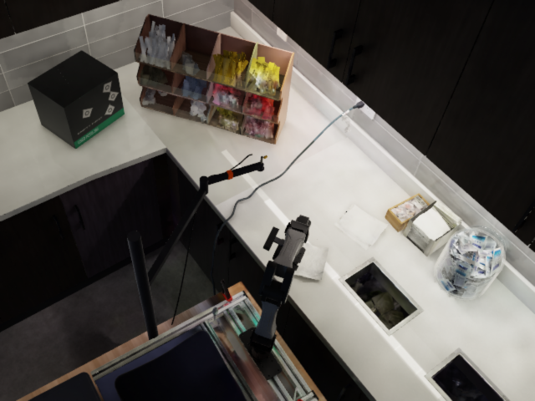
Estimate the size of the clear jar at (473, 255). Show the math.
Actual size ~ 30.6 cm
Edges: (448, 294), (492, 228)
Size in pixels = sqrt((492 - 448)**2 + (294 - 228)**2) = 79 px
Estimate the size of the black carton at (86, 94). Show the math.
Actual size ~ 41.8 cm
Edges: (41, 122), (117, 75)
Size in pixels = sqrt((117 - 41)**2 + (122 - 75)**2) = 89 px
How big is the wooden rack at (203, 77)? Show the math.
Actual size ~ 70.1 cm
Edges: (134, 55), (288, 99)
Size in pixels = sqrt((288 - 134)**2 + (99 - 55)**2) = 160 px
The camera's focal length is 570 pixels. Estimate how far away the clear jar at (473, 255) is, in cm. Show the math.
Depth = focal length * actual size / size in pixels = 570 * 30.6 / 79 = 220.8 cm
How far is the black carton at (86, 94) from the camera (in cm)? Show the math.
Depth = focal length * actual size / size in pixels = 570 * 41.8 / 89 = 267.7 cm
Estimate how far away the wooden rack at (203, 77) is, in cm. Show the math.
Depth = focal length * actual size / size in pixels = 570 * 70.1 / 160 = 249.7 cm
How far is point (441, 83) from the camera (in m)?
1.664
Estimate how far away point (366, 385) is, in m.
2.002
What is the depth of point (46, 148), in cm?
255.3
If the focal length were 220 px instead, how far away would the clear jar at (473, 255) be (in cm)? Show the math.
Depth = focal length * actual size / size in pixels = 220 * 30.6 / 79 = 85.2 cm
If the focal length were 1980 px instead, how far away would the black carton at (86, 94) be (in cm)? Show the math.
Depth = focal length * actual size / size in pixels = 1980 * 41.8 / 89 = 929.9 cm
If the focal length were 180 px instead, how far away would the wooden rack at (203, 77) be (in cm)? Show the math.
Depth = focal length * actual size / size in pixels = 180 * 70.1 / 160 = 78.9 cm
